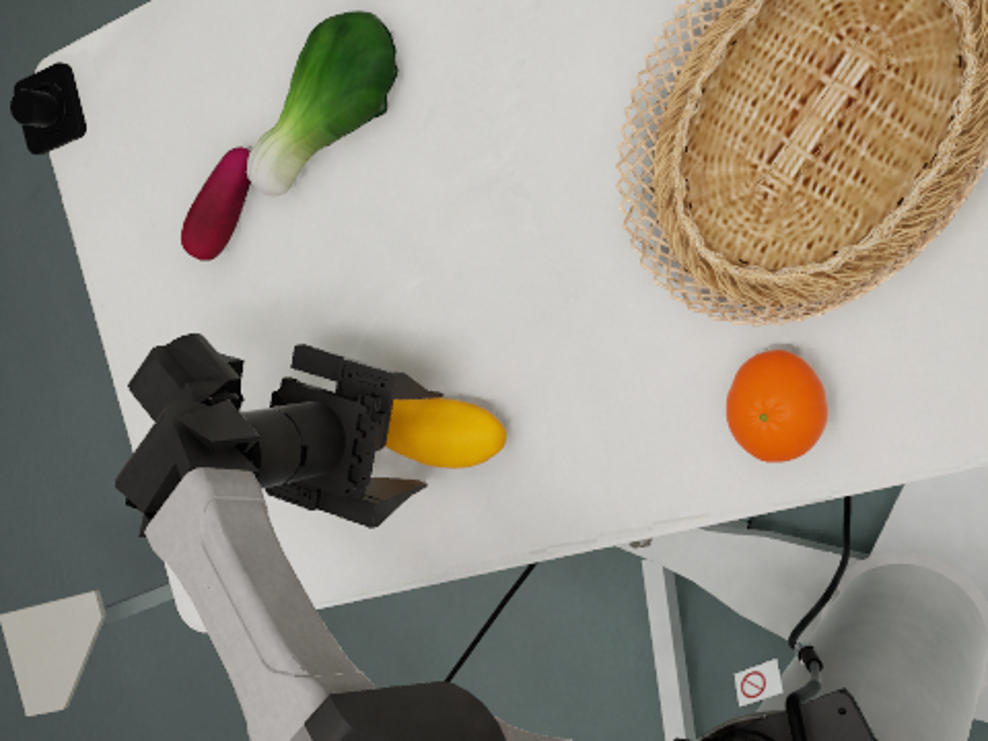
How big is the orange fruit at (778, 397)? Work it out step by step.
True size: about 8.2 cm
Edge pixels: (778, 349), (778, 463)
Size in the image = 463 - 349 = 114 px
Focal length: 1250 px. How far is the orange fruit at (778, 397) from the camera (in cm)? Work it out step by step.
Depth = focal length * true size / size in the image = 1250 * 8.2 / 114 = 89.9 cm
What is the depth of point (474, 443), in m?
1.01
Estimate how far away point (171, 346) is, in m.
0.89
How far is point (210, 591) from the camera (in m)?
0.75
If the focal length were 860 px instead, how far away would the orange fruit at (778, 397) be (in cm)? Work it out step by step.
Depth = focal length * true size / size in the image = 860 * 8.2 / 114 = 61.9 cm
